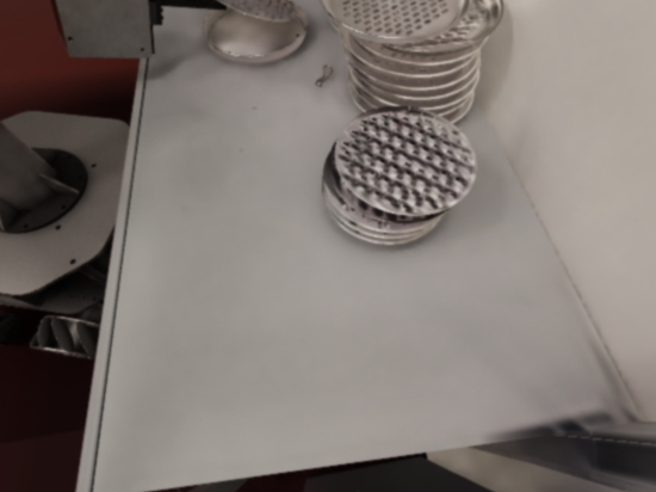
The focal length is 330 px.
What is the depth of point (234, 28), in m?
0.475
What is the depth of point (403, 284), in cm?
30.0
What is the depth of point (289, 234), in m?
0.324
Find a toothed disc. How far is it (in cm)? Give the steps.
Location: (414, 161)
Endpoints: (335, 161), (475, 161)
Size in the image = 475 - 335 = 140 px
Real size ~ 11.9 cm
Depth = focal length * real size / size in the image = 330 * 11.9 / 140 = 28.1 cm
